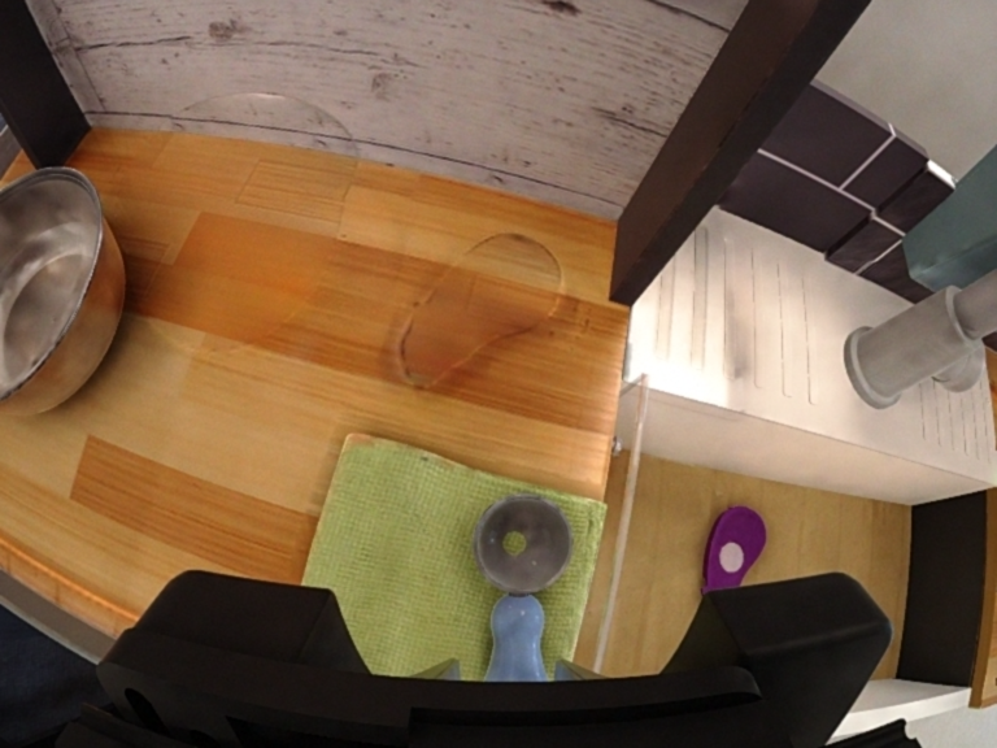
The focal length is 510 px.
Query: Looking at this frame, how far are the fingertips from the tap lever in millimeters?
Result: 275
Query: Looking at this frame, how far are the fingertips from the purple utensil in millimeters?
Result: 216
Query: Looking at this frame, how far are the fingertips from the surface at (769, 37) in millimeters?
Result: 200
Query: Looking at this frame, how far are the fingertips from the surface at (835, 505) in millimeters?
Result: 309
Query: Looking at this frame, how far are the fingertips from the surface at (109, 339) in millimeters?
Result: 204
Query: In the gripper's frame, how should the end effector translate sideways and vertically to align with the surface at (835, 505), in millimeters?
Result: right 248; down 62
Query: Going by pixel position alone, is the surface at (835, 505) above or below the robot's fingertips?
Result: above
